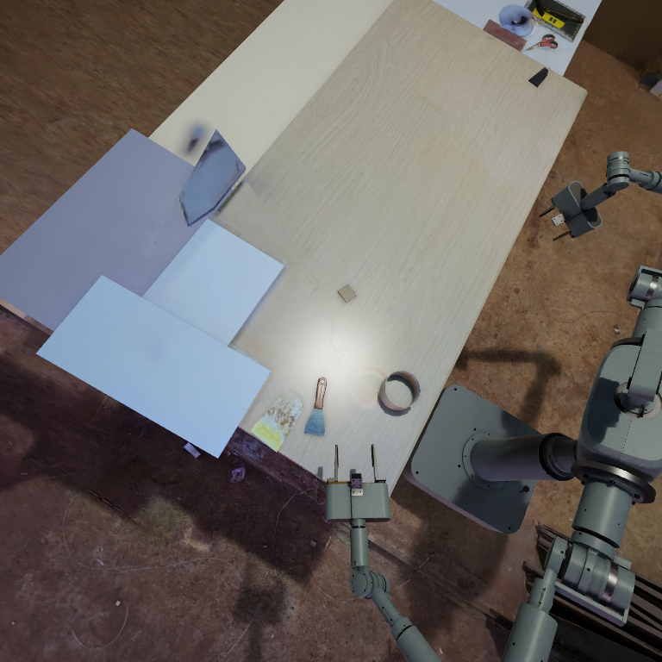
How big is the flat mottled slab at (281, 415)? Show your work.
Real size: about 17.2 cm
Edges: (262, 441), (298, 394)
Apparent size = sqrt((298 - 262)^2 + (441 - 394)^2) = 59 px
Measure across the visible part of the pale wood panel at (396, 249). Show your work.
Real size: about 96.0 cm
Edges: (245, 175), (488, 295)
Apparent size = sqrt((488 - 245)^2 + (295 - 175)^2) = 271 px
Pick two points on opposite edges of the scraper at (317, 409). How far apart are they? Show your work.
Real size: about 17.3 cm
Edges: (314, 434), (323, 377)
Apparent size = sqrt((323 - 314)^2 + (434 - 377)^2) = 58 px
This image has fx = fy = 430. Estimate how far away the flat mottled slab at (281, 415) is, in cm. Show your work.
Depth = focal length * real size / apparent size = 430 * 17.2 / 59 = 125.4 cm
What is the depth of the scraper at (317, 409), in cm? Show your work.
Depth = focal length * real size / apparent size = 430 * 17.3 / 58 = 128.3 cm
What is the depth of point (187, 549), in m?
2.08
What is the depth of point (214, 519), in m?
2.14
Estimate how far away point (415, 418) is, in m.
1.36
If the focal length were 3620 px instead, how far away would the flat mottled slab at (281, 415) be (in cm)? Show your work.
Depth = focal length * real size / apparent size = 3620 * 17.2 / 59 = 1055.3 cm
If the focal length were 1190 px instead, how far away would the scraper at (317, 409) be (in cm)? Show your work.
Depth = focal length * real size / apparent size = 1190 * 17.3 / 58 = 354.9 cm
